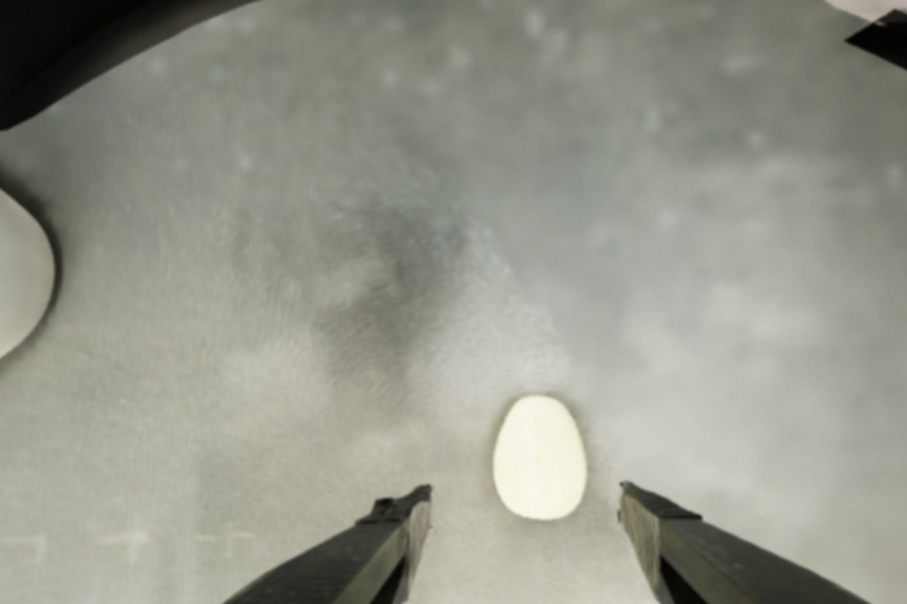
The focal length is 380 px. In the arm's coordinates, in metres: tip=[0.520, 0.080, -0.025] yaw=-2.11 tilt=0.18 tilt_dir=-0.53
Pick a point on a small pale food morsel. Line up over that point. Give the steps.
Small pale food morsel: pixel (556, 483)
Where the gripper would land: (521, 466)
Offset right in the picture ~ 0.014 m
Offset up in the picture ~ -0.006 m
Picture right, in the arm's axes = (cos(yaw), sin(yaw)) = (cos(-2.11), sin(-2.11)) = (-0.513, -0.858)
Picture up, in the arm's axes = (-sin(yaw), cos(yaw)) = (0.858, -0.513)
Move = offset right * picture right + offset up * picture up = 0.014 * (-0.513, -0.858) + (-0.006) * (0.858, -0.513) = (-0.012, -0.009) m
New position = tip + move = (0.520, 0.080) + (-0.012, -0.009) = (0.508, 0.071) m
Distance to move = sqrt((-0.012)**2 + (-0.009)**2) = 0.015 m
Lined up already (within 0.02 m)? 0.015 < 0.02, so yes
